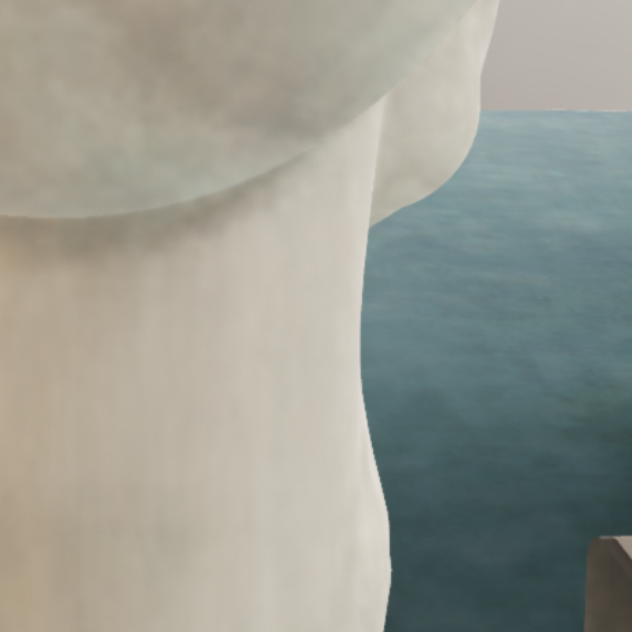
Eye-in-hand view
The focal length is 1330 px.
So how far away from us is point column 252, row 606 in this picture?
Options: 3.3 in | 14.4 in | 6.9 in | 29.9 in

6.9 in

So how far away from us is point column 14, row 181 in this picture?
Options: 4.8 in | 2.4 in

4.8 in

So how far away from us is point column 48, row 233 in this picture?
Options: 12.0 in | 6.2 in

6.2 in

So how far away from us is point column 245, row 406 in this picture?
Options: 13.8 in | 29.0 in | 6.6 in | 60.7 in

6.6 in

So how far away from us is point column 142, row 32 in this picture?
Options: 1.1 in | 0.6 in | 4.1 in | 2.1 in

4.1 in

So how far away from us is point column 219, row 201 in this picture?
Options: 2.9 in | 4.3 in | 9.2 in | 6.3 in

6.3 in

